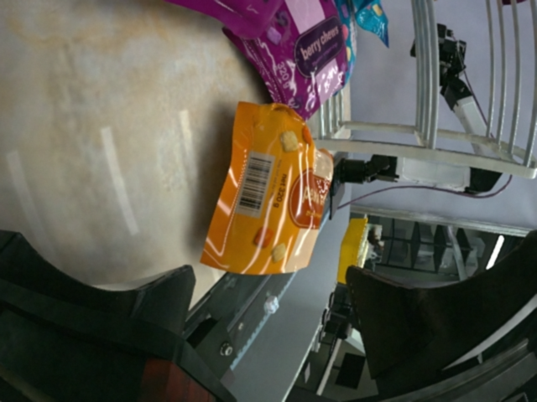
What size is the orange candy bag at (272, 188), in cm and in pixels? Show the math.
True span ≈ 12.9 cm
Endpoints: (252, 274), (292, 108)
Span in the image = √((292 − 252)² + (274 − 108)²) = 171 px
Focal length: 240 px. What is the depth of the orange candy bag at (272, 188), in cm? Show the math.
Distance from the camera = focal length × true span ÷ span in the image = 240 × 12.9 ÷ 171 = 18.1 cm
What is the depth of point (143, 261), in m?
0.132
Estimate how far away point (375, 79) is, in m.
0.726
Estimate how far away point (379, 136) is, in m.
0.804
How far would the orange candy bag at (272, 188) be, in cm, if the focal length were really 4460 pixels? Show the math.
Distance from the camera = focal length × true span ÷ span in the image = 4460 × 12.9 ÷ 171 = 336.5 cm
